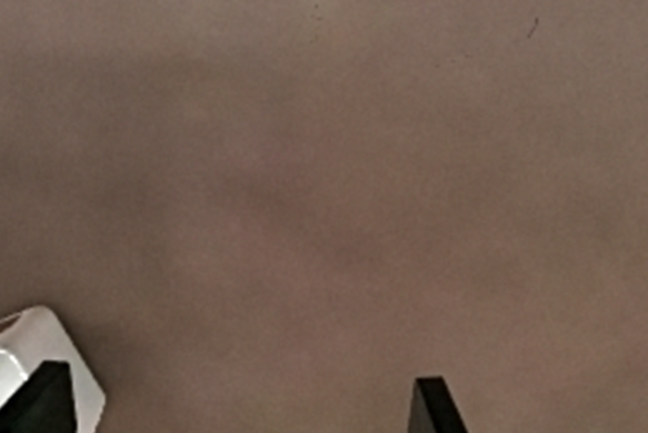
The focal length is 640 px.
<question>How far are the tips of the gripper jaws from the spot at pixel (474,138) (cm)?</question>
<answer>43.2 centimetres</answer>
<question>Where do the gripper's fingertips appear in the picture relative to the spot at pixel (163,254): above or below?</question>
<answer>below</answer>
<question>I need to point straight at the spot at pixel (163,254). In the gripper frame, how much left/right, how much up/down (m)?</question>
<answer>left by 0.113 metres, down by 0.084 metres</answer>
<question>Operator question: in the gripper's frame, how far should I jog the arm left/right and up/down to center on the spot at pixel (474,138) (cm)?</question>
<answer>right by 16.7 centimetres, up by 2.9 centimetres</answer>
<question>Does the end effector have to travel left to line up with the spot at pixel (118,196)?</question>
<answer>yes</answer>
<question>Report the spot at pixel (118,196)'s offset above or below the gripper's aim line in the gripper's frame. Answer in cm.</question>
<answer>down by 2.8 centimetres</answer>
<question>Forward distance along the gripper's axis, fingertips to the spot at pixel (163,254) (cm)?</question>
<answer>41.7 centimetres</answer>
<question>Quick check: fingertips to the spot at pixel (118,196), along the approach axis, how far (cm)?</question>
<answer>41.0 centimetres</answer>
